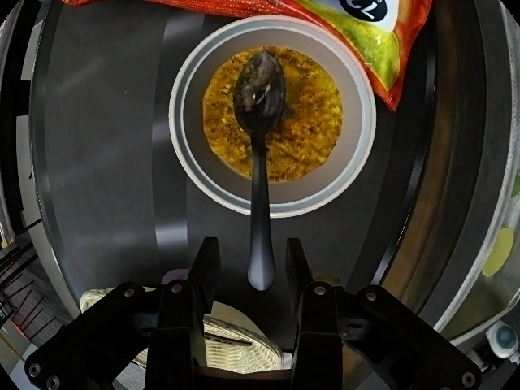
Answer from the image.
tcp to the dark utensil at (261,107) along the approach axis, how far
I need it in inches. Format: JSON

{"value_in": 1.6}

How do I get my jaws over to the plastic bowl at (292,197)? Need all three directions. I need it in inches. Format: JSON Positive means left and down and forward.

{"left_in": -1.0, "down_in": -0.9, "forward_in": 1.1}

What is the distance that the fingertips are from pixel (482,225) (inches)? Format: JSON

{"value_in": 9.0}

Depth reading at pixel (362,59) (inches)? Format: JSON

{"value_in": 3.7}

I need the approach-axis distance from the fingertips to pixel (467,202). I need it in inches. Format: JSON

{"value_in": 0.7}

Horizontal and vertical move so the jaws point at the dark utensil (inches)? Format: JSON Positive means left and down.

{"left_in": -0.2, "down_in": -3.0}

